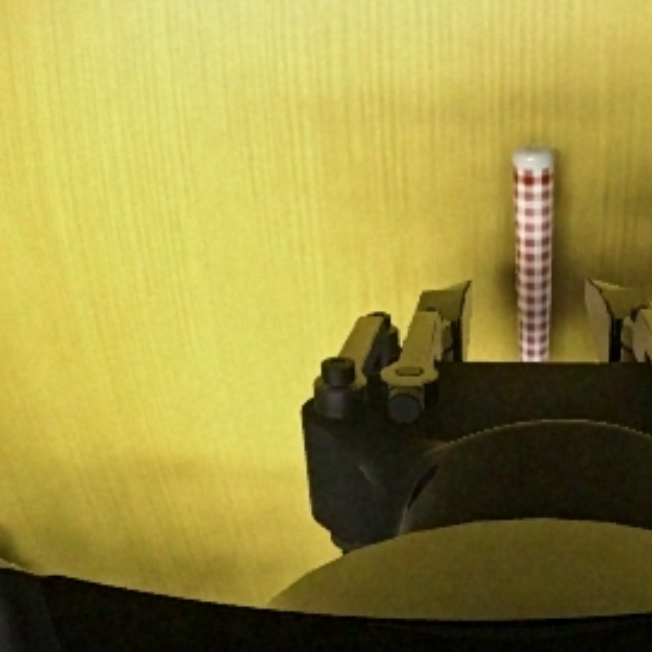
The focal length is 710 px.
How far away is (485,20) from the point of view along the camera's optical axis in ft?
0.702

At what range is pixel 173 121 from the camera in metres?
0.258

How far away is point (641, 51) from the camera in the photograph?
0.206m

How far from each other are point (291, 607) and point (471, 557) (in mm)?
16

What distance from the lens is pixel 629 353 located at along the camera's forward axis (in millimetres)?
164

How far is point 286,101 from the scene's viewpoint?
24.4 centimetres

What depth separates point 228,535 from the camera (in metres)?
0.362

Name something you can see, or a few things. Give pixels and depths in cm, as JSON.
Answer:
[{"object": "utensil", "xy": [528, 209], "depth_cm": 22.9}]

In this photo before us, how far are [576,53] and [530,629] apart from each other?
0.232m

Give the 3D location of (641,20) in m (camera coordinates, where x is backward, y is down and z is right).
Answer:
(-0.201, -0.100, 0.102)

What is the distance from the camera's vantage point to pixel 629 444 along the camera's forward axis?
92 mm

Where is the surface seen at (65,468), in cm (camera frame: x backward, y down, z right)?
(-36.9, 8.0, -14.3)

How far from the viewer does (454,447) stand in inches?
4.13
